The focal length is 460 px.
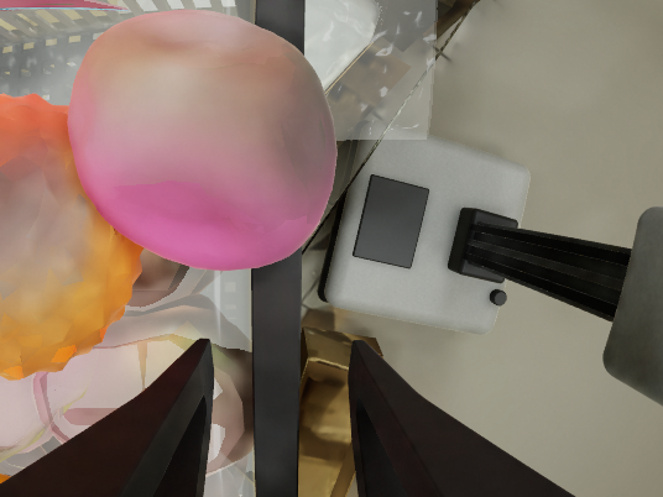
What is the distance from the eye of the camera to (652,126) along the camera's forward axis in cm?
138.2

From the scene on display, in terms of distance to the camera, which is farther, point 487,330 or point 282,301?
point 487,330

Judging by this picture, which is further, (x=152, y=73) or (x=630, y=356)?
(x=630, y=356)

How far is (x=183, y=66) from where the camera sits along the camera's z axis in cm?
6.3

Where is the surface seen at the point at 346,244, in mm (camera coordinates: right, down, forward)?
(37, -10, 1094)

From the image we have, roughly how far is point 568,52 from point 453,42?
16.94 inches

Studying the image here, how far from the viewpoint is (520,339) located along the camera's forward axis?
140.4cm

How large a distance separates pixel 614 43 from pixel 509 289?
0.97 metres

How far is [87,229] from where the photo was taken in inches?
2.80

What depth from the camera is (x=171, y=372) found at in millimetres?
87

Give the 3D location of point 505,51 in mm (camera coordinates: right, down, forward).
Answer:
(550, -614, 1286)

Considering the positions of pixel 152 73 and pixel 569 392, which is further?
pixel 569 392

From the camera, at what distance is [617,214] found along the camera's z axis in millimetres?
1399

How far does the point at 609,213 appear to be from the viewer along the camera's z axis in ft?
4.57

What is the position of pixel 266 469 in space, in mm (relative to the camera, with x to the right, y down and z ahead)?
(-15, 55, 104)

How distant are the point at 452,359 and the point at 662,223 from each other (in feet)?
3.63

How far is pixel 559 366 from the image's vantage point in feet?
4.72

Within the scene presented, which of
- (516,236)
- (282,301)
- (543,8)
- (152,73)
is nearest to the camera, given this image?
(152,73)

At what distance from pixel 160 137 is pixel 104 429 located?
0.150 ft

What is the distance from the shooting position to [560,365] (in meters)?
1.44

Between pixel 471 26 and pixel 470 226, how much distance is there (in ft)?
2.24

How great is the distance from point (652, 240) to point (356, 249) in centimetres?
77.2

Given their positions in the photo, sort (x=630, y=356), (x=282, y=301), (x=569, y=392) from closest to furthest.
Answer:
1. (x=282, y=301)
2. (x=630, y=356)
3. (x=569, y=392)
